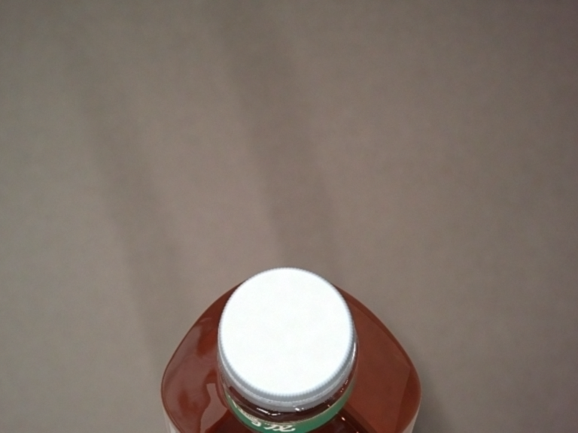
Q1. how far away is pixel (467, 16) from the camera in this shot
A rough figure will do.
A1. 99cm

Q2. how far away is pixel (570, 8) from the camera in this shot
A rough figure will do.
A2. 100cm

Q3. Compute the norm of the vector from pixel (78, 110) to pixel (74, 328). A rough figure will do.
A3. 9cm

